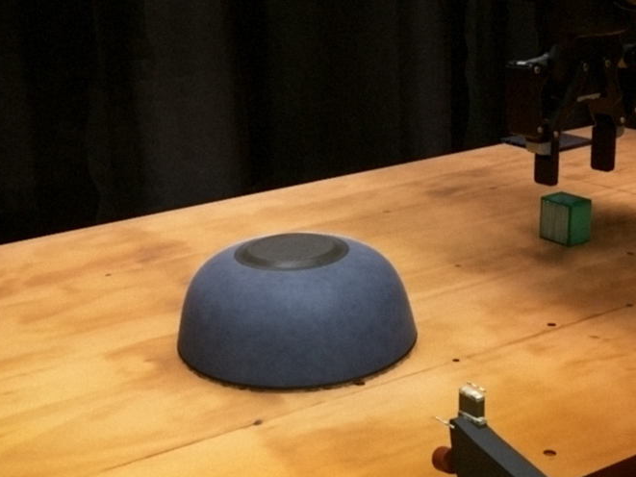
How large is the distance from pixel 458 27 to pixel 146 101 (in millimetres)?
422

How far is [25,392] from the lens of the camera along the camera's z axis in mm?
594

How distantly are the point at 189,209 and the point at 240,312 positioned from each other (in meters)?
0.417

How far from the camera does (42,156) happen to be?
36.86 inches

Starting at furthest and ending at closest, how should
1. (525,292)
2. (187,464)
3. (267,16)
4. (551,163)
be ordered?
(267,16), (551,163), (525,292), (187,464)

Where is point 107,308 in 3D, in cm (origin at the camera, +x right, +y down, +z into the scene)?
(-16.7, 5.5, 72.8)

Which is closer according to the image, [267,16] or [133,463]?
[133,463]

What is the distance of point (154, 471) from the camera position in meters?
0.498

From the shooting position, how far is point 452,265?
784 mm

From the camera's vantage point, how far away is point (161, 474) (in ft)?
1.626

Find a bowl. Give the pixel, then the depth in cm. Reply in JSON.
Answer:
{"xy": [342, 300], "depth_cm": 58.7}

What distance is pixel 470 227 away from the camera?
880mm

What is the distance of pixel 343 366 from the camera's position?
0.583 meters

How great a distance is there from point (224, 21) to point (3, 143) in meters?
0.264

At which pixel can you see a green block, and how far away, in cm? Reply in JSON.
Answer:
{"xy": [570, 227], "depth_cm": 80.6}

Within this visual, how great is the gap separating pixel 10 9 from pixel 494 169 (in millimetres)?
550

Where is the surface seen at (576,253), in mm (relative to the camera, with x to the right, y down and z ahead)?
(218, 13, 799)

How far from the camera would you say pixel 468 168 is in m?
1.087
